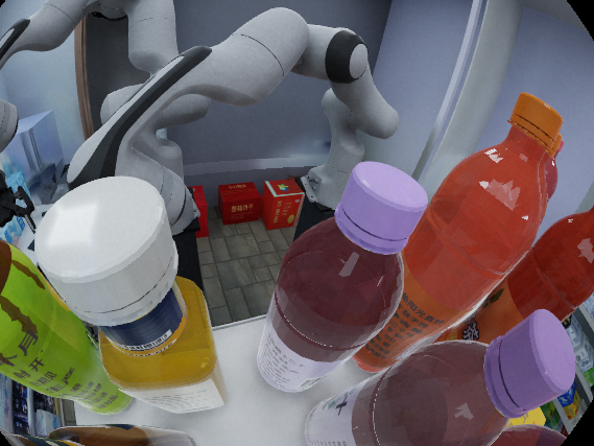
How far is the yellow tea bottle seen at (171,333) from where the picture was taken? 7.4cm
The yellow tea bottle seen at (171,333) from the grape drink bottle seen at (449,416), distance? 10.1cm
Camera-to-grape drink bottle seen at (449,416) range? 5.2cm
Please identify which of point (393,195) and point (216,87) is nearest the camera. Point (393,195)
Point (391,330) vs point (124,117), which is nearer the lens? Point (391,330)
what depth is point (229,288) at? 193.0cm
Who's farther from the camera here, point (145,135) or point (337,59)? Point (145,135)
